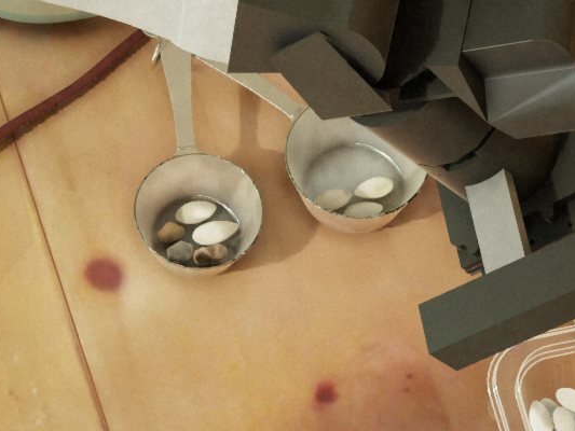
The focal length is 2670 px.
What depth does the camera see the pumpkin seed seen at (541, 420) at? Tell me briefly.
About 121.6 centimeters.

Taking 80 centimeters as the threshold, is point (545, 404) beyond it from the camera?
Yes.

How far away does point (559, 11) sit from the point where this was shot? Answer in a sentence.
Point (559, 11) sits about 108.9 centimeters away.

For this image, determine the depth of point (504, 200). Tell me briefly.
Maybe 117.9 centimeters.

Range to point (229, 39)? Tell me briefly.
Depth: 109.9 centimeters.

